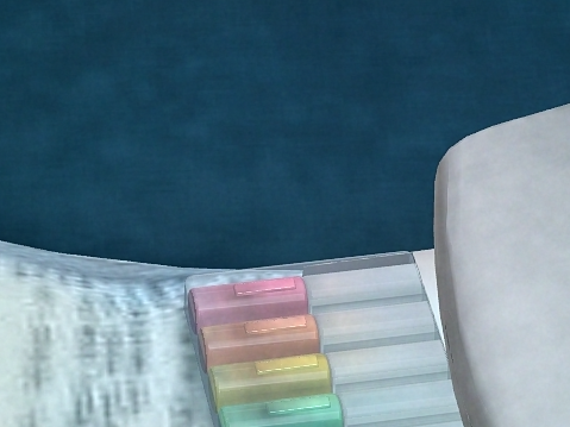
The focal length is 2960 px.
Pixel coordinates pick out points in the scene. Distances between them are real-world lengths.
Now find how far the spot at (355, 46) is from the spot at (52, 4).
10.2 cm.
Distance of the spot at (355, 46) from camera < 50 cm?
No.
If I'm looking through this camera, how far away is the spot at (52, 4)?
98.8 cm.
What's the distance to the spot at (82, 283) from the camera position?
87.4 cm.
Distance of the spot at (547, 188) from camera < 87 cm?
Yes.
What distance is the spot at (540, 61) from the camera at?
97.5 cm.
